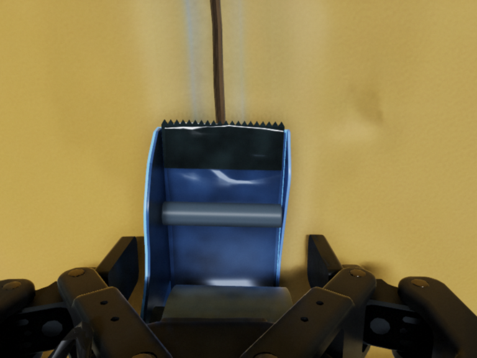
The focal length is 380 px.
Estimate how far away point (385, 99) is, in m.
0.15
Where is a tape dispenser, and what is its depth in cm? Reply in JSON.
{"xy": [243, 206], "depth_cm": 16.1}
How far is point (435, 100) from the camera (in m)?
0.15
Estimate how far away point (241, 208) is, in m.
0.16
